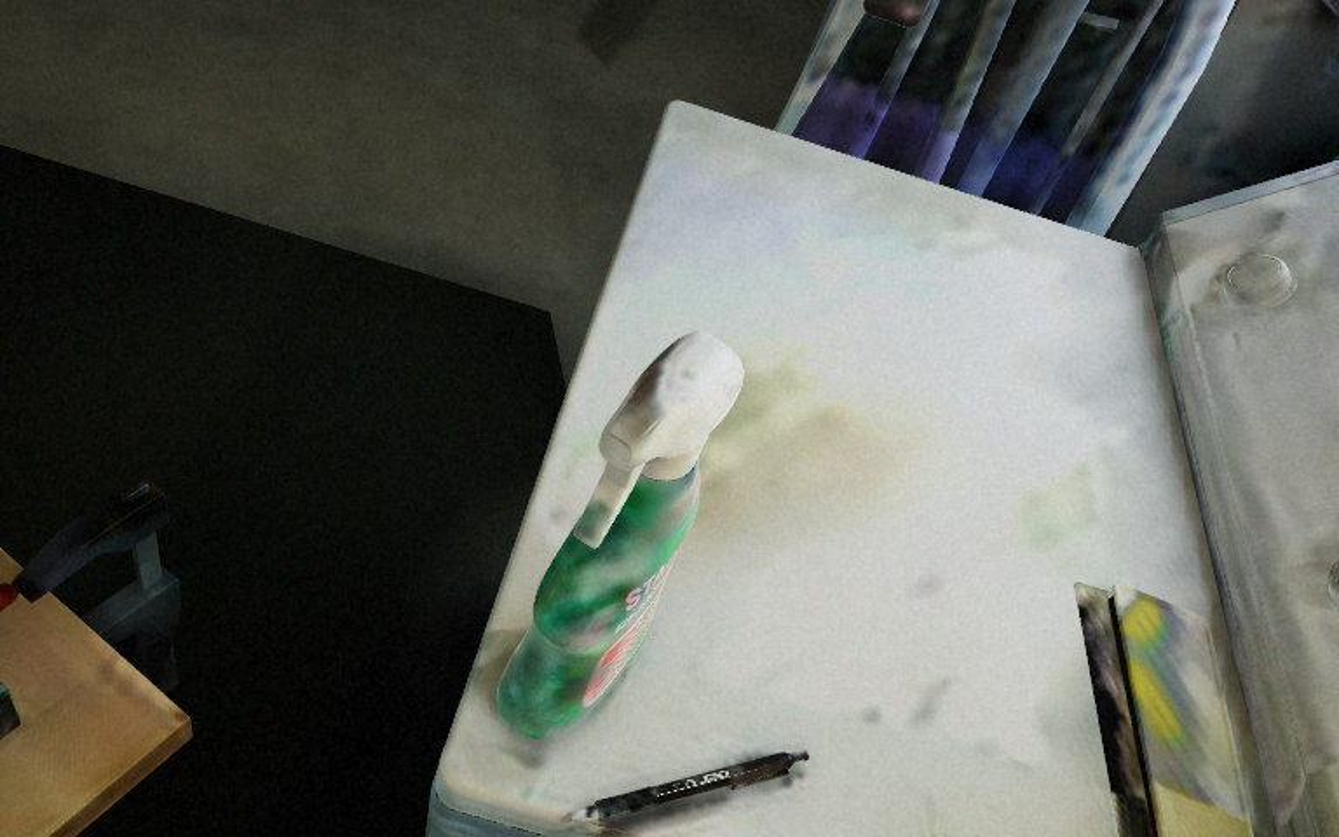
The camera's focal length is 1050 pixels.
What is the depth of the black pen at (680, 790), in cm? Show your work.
Physical size ≈ 14.3 cm
Edge pixels: (570, 820), (808, 757)
Size in pixels = sqrt((808 - 570)^2 + (820 - 757)^2) = 246 px
Distance = focal length * physical size / size in pixels = 1050 * 14.3 / 246 = 61.0 cm
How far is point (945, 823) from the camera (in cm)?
60.6
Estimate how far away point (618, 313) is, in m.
0.821
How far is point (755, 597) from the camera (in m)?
0.677
